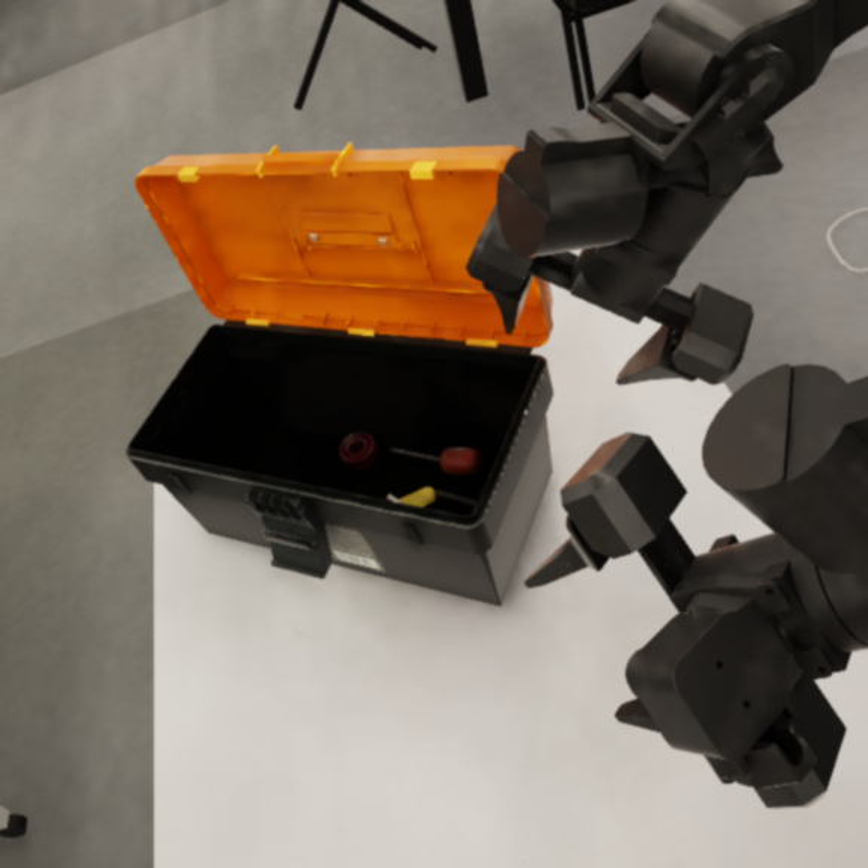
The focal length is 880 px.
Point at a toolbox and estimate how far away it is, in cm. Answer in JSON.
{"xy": [311, 347], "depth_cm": 85.9}
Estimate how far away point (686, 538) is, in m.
0.752
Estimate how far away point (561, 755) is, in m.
0.672
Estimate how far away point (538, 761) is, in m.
0.675
